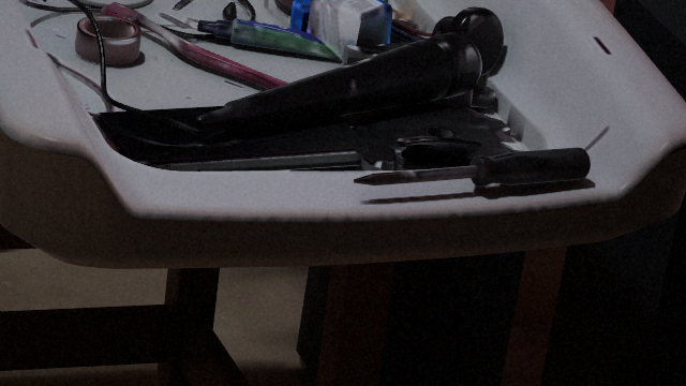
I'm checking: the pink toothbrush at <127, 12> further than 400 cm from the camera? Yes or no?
No.
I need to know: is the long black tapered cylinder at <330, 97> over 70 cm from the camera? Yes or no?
Yes.
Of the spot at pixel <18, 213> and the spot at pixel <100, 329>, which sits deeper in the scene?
The spot at pixel <100, 329>.
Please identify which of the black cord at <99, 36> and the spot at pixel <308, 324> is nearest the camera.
The black cord at <99, 36>.
